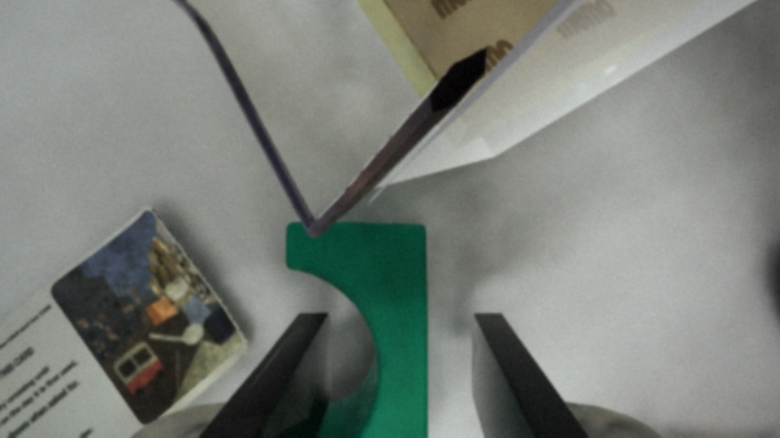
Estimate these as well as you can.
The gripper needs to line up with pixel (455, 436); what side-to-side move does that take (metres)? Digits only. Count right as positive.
+0.015
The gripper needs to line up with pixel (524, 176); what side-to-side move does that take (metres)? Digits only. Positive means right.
+0.038
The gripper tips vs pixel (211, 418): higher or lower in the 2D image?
higher
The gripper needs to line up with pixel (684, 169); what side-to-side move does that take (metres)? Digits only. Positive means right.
+0.089
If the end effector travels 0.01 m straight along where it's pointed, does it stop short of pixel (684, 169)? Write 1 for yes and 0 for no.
1
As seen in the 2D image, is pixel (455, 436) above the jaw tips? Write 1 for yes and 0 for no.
0
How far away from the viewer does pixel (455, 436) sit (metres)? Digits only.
0.085
